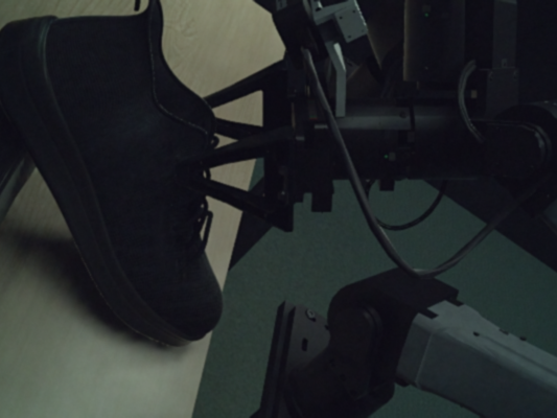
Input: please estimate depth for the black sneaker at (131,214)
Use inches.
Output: 26
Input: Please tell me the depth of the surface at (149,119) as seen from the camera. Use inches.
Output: 26
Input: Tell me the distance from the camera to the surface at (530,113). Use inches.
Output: 24
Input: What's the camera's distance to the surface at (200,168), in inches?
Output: 25
